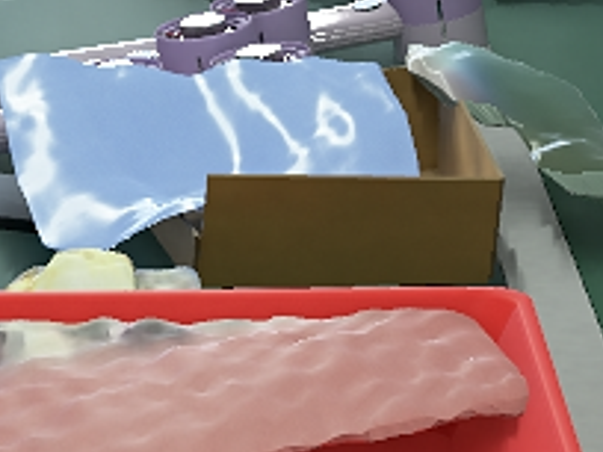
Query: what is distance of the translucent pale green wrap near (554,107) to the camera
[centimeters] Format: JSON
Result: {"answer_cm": 284}
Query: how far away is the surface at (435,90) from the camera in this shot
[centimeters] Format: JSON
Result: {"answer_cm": 286}
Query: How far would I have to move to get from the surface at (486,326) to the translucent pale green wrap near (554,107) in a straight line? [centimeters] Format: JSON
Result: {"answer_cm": 33}
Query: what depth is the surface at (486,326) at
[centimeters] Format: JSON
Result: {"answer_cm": 254}
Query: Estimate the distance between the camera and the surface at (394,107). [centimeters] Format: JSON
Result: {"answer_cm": 286}
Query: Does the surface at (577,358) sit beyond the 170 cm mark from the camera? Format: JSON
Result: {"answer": true}
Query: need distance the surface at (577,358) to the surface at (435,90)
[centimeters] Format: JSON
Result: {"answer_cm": 29}
